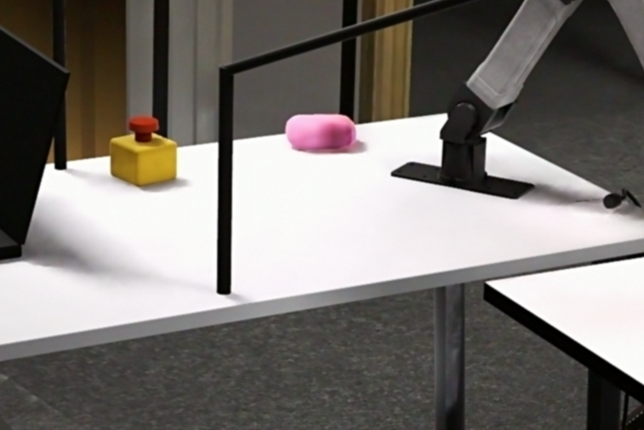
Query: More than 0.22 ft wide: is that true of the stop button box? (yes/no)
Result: Yes.
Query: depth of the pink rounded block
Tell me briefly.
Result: Around 11 ft.
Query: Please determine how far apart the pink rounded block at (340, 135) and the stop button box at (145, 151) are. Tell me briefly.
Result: roughly 1 ft
